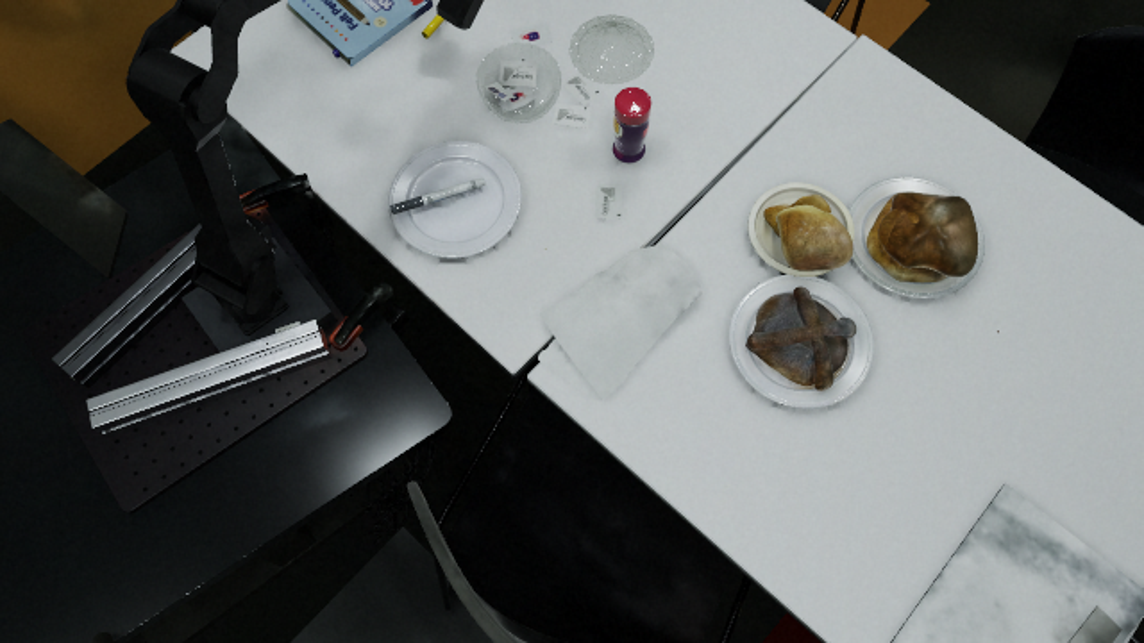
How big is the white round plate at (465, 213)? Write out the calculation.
Physical size: about 18.9 cm
Endpoints: (388, 199), (521, 199)
Size in pixels = 521 - 388 = 133 px
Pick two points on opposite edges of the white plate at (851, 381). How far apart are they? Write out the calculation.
Physical size: about 19.1 cm
Endpoints: (729, 342), (874, 342)
Size in pixels = 874 - 729 = 145 px
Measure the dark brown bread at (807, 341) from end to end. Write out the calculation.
Physical size: about 12.8 cm
Endpoints: (759, 308), (841, 364)
Size in pixels = sqrt((841 - 759)^2 + (364 - 308)^2) = 99 px
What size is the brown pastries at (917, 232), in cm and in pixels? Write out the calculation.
Physical size: about 12.3 cm
Endpoints: (879, 228), (977, 239)
Size in pixels = sqrt((977 - 879)^2 + (239 - 228)^2) = 99 px
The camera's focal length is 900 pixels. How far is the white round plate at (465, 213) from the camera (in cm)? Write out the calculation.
Distance = focal length * physical size / size in pixels = 900 * 18.9 / 133 = 127.9 cm
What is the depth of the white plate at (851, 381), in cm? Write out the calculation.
Distance = focal length * physical size / size in pixels = 900 * 19.1 / 145 = 118.6 cm
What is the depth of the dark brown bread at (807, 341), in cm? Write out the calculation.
Distance = focal length * physical size / size in pixels = 900 * 12.8 / 99 = 116.4 cm
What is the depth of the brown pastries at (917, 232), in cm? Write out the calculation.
Distance = focal length * physical size / size in pixels = 900 * 12.3 / 99 = 111.8 cm
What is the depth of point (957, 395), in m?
1.176
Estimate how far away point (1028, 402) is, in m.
1.171
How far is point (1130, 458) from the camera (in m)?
1.143
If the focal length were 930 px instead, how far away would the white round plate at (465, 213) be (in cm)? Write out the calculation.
Distance = focal length * physical size / size in pixels = 930 * 18.9 / 133 = 132.2 cm
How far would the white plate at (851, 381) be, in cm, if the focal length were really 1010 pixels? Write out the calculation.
Distance = focal length * physical size / size in pixels = 1010 * 19.1 / 145 = 133.0 cm
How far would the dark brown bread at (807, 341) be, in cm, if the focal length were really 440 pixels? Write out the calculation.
Distance = focal length * physical size / size in pixels = 440 * 12.8 / 99 = 56.9 cm
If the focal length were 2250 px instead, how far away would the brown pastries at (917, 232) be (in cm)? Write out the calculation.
Distance = focal length * physical size / size in pixels = 2250 * 12.3 / 99 = 279.5 cm
